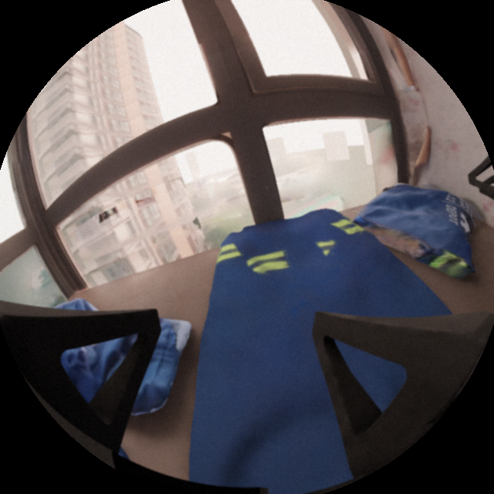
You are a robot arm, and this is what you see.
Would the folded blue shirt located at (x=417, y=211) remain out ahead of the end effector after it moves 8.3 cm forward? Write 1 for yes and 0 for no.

1

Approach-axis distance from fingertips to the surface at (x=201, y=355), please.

7.7 cm

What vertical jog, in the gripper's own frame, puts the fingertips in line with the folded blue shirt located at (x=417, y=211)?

8.9 cm up

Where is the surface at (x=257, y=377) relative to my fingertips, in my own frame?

1.6 cm to the right, 8.7 cm down, 4.1 cm forward

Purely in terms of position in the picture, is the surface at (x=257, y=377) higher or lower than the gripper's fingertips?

lower

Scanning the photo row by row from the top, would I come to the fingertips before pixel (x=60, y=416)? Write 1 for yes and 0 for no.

1

